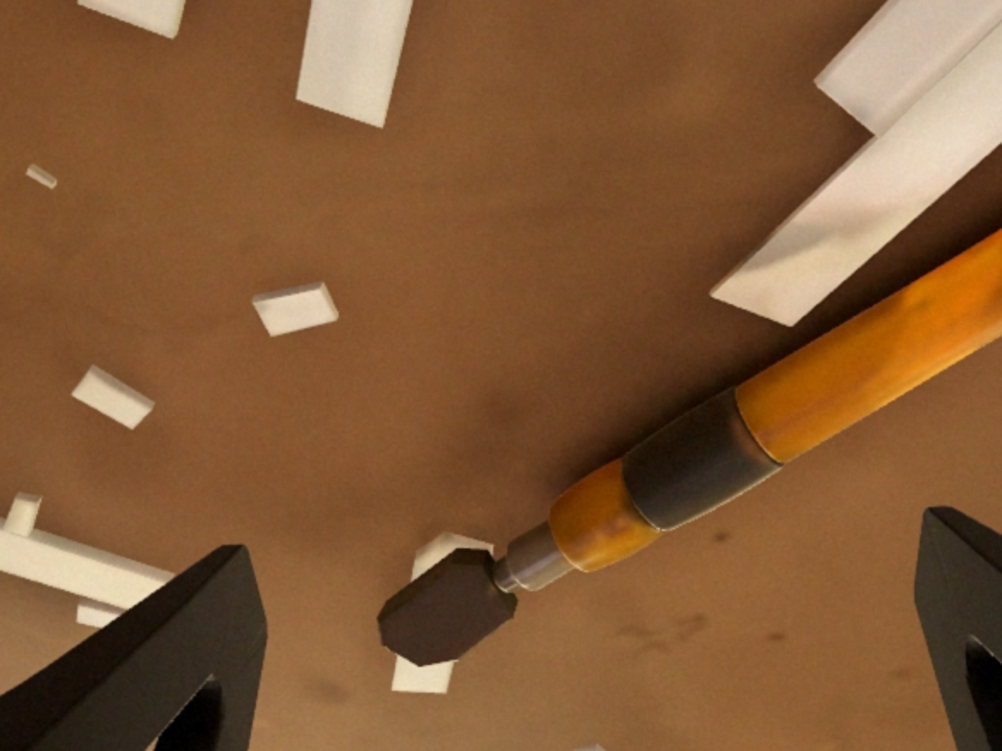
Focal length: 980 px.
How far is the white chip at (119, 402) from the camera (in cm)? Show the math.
True size ≈ 1.2 cm
Opposite edges: (82, 379), (143, 417)
Size in the image = √((143 − 82)² + (417 − 379)²) = 72 px
Distance = focal length × true size ÷ size in the image = 980 × 1.2 ÷ 72 = 16.3 cm
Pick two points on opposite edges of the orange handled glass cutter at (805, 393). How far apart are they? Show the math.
True size ≈ 1.4 cm
Opposite edges: (784, 357), (830, 436)
Size in the image = √((830 − 784)² + (436 − 357)²) = 91 px
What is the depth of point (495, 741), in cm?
22.5
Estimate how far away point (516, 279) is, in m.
0.156
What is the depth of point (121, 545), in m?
0.192
